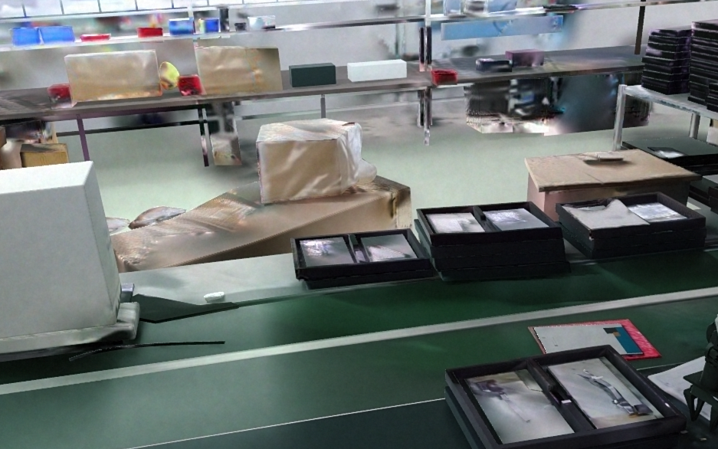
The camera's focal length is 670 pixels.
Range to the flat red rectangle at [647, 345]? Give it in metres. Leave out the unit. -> 1.80
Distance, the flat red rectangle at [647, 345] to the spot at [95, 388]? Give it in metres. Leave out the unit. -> 1.46
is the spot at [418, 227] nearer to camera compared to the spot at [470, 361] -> no
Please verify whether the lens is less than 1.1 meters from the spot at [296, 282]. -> no
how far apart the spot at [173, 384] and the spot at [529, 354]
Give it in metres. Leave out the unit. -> 0.94
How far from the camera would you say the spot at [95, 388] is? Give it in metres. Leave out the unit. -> 1.71
